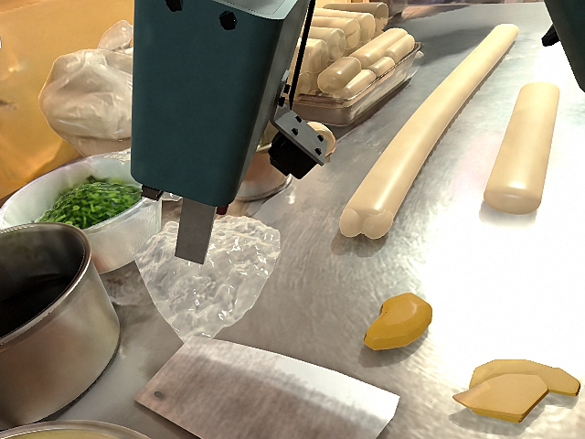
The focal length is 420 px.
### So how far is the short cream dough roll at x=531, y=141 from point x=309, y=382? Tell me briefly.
Somewhere around 0.410 metres.

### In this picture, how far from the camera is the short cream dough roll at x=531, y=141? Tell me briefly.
Close to 0.521 metres.

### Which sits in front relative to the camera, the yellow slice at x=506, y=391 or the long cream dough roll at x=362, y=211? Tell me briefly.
Looks like the yellow slice.

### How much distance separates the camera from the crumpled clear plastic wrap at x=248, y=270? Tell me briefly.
Approximately 0.428 metres.

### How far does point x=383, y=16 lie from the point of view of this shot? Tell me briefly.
I'd say 0.816 metres.

